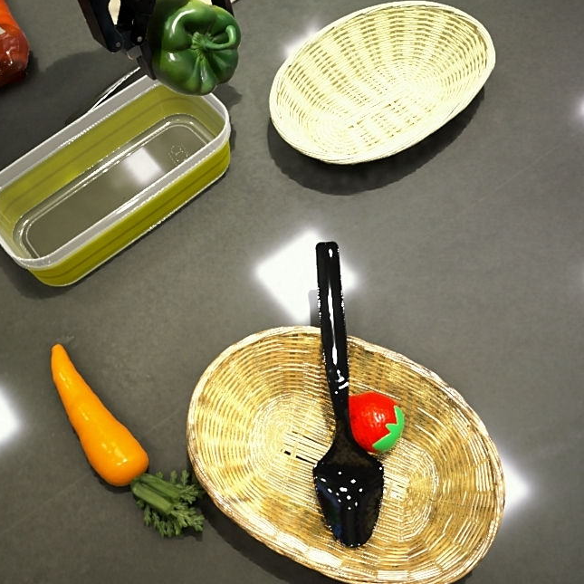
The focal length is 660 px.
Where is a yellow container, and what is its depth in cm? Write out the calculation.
Location: (91, 165)
Opposite edges: (5, 249), (219, 101)
Apparent span = sqrt((219 - 5)^2 + (249 - 101)^2) = 260 px
Real span ≈ 24.4 cm
Distance from the camera = focal length * real span / apparent span = 660 * 24.4 / 260 = 61.9 cm
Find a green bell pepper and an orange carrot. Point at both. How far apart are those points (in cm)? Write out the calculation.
Green bell pepper: at (187, 58), depth ≈ 52.9 cm
Orange carrot: at (93, 418), depth ≈ 51.7 cm
Gap across the image ≈ 29.6 cm
Depth gap = 52.9 - 51.7 = 1.2 cm
Total distance = sqrt(gap across the image^2 + depth gap^2) = sqrt(29.6^2 + 1.2^2) = 29.6 cm
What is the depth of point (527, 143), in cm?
63.2
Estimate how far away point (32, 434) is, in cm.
55.0
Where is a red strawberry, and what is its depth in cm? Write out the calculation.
Location: (381, 411)
Opposite edges: (376, 392), (376, 454)
Apparent span = 454 - 392 = 62 px
Real span ≈ 4.5 cm
Distance from the camera = focal length * real span / apparent span = 660 * 4.5 / 62 = 47.9 cm
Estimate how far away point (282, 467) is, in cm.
50.7
